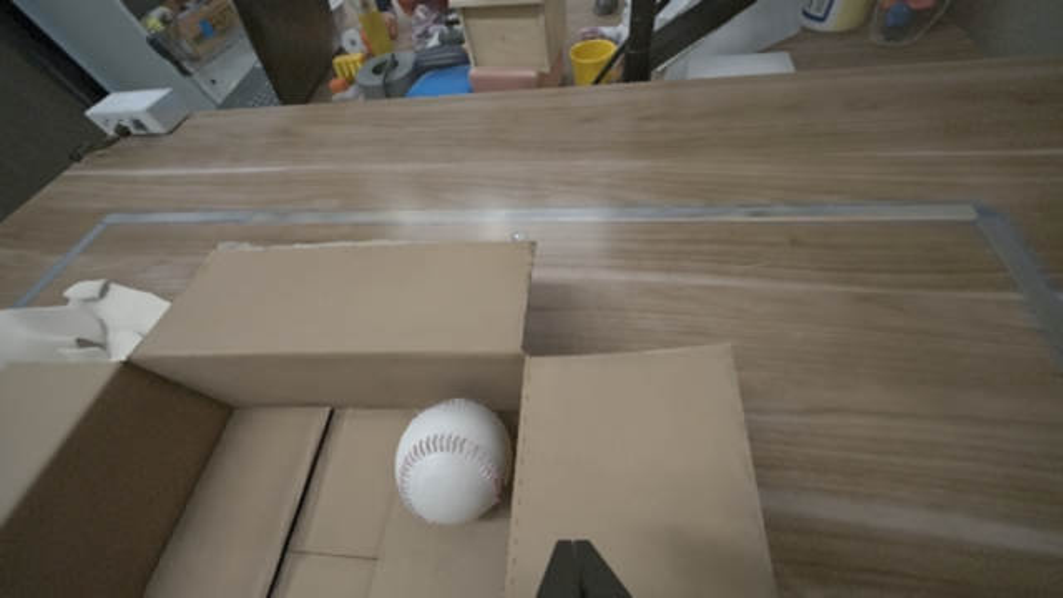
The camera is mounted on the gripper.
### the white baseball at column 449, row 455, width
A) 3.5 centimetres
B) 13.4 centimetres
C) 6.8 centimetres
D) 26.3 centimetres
C) 6.8 centimetres

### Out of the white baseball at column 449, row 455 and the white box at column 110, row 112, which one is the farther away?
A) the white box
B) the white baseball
A) the white box

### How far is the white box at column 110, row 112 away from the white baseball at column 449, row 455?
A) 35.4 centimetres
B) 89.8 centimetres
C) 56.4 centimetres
B) 89.8 centimetres

